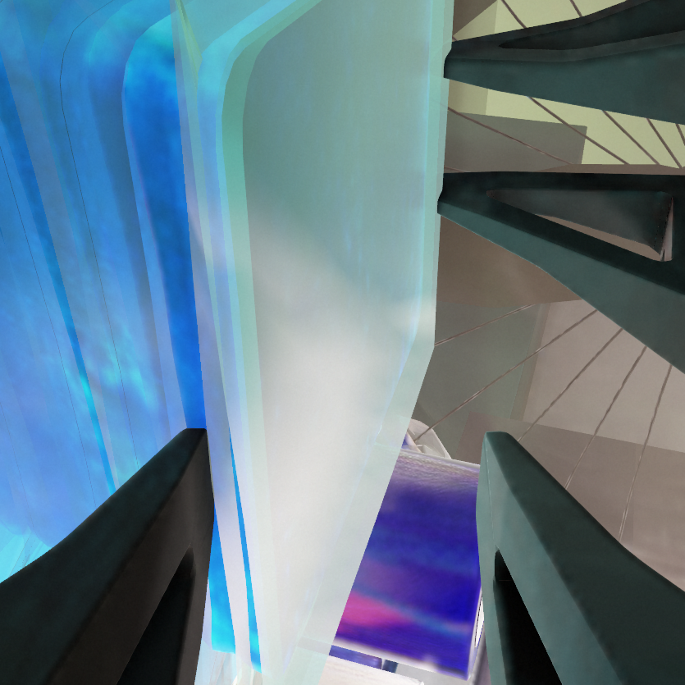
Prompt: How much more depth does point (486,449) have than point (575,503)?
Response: It's 2.1 centimeters deeper.

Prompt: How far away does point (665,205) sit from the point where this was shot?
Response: Close to 22.6 centimeters.

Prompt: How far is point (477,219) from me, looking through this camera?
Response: 21.1 centimeters or so.

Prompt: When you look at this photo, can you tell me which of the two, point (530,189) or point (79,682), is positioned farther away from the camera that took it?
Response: It's point (530,189).

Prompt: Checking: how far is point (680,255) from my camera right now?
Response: 19.9 centimeters or so.

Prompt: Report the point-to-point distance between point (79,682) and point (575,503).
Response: It comes to 4.9 centimeters.

